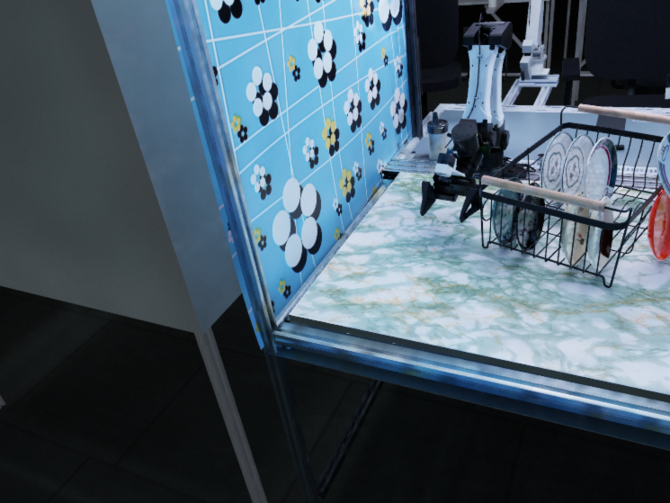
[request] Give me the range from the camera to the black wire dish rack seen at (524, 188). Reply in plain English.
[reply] The estimated depth of the black wire dish rack seen at (524, 188) from the camera is 1.11 m.
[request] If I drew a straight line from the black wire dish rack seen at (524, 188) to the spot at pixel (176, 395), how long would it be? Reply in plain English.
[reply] Measured point to point, the black wire dish rack seen at (524, 188) and the spot at pixel (176, 395) are 1.54 m apart.
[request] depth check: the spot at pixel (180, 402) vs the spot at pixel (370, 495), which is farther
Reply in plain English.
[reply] Out of the spot at pixel (180, 402) and the spot at pixel (370, 495), the one further from the camera is the spot at pixel (180, 402).
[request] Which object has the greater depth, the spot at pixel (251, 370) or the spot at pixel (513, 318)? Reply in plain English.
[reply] When the spot at pixel (251, 370) and the spot at pixel (513, 318) are compared by camera distance, the farther is the spot at pixel (251, 370).
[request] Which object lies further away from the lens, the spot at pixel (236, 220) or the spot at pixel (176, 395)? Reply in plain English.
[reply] Of the spot at pixel (236, 220) and the spot at pixel (176, 395), the more remote from the camera is the spot at pixel (176, 395).
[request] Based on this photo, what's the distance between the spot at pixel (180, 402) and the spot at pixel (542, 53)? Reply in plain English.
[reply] Straight-line distance, the spot at pixel (180, 402) to the spot at pixel (542, 53): 1.86 m.
